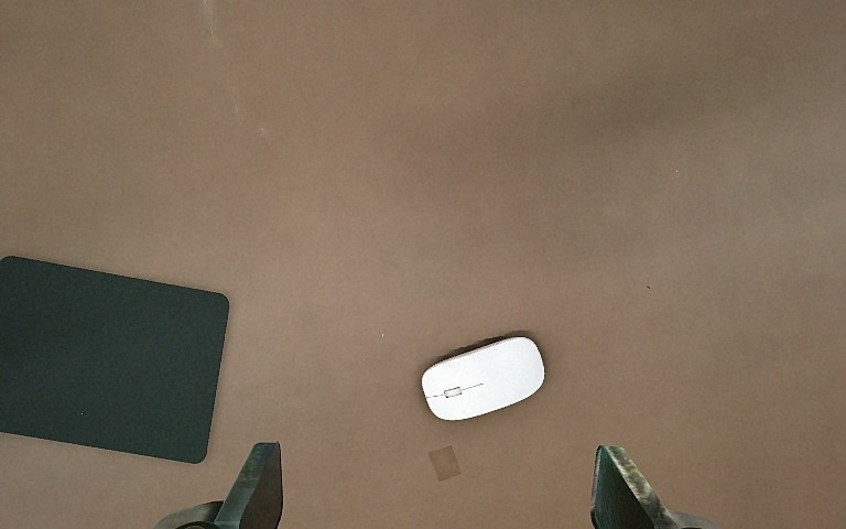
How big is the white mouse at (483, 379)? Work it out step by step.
Real size: about 11.2 cm
Edges: (426, 399), (541, 360)
Size in the image = sqrt((541 - 426)^2 + (399 - 360)^2) = 121 px
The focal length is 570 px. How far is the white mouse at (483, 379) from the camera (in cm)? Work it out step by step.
Distance = focal length * real size / size in the image = 570 * 11.2 / 121 = 52.8 cm
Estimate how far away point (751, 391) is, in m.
0.55
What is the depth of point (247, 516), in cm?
12.5
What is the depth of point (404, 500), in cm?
55.1
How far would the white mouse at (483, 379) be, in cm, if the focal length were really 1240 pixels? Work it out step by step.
Distance = focal length * real size / size in the image = 1240 * 11.2 / 121 = 114.8 cm
